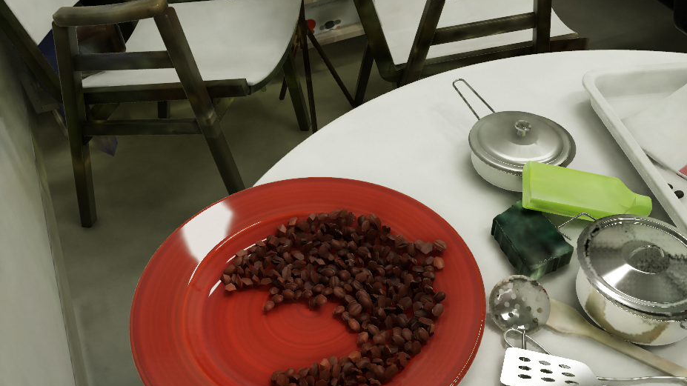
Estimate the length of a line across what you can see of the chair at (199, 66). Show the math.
True size ≈ 64.3 cm
Endpoints: (37, 77), (294, 60)
Apparent size = √((294 - 37)² + (77 - 60)²) = 258 px
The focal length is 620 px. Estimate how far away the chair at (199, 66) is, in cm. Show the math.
Distance from the camera = focal length × true size / apparent size = 620 × 64.3 / 258 = 154.5 cm
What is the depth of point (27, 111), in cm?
178.6
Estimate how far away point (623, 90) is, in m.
0.685
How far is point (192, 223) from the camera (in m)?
0.515
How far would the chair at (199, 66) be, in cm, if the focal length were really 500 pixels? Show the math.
Distance from the camera = focal length × true size / apparent size = 500 × 64.3 / 258 = 124.6 cm
